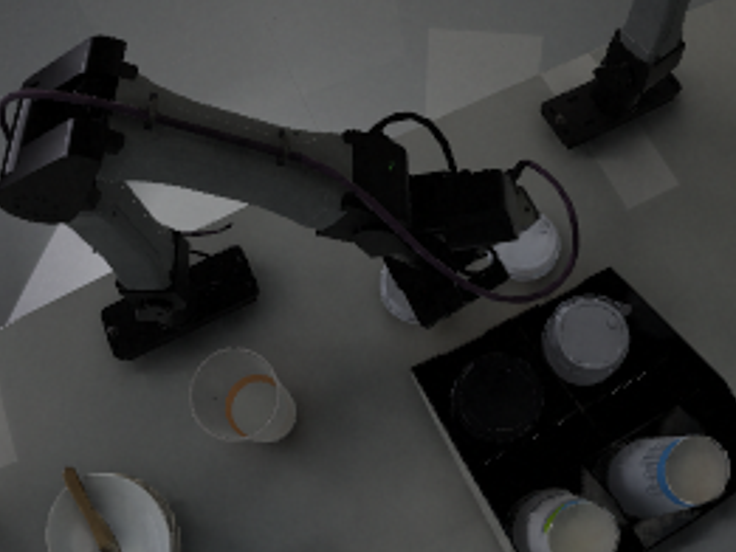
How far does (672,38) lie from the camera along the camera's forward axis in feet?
2.197

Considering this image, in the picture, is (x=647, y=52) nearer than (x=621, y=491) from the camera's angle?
No

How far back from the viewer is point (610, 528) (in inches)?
19.92

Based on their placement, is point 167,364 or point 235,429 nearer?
point 235,429

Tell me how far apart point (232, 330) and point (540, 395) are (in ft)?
1.223

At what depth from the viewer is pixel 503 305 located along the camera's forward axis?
31.28 inches

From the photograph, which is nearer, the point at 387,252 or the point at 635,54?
the point at 387,252

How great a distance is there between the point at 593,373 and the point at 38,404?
2.221 feet

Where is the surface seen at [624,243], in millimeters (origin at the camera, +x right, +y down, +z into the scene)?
(315, -37, 803)

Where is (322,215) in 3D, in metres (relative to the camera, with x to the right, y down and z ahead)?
(-0.033, -0.043, 0.493)

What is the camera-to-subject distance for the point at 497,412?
2.130 ft

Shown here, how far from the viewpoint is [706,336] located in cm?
75.3

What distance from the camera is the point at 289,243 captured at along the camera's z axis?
84.7cm

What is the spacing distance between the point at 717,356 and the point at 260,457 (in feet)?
1.803

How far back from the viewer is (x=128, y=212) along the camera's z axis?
55.4cm

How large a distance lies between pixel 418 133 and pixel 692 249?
38.5 centimetres

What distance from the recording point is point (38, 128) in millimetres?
430
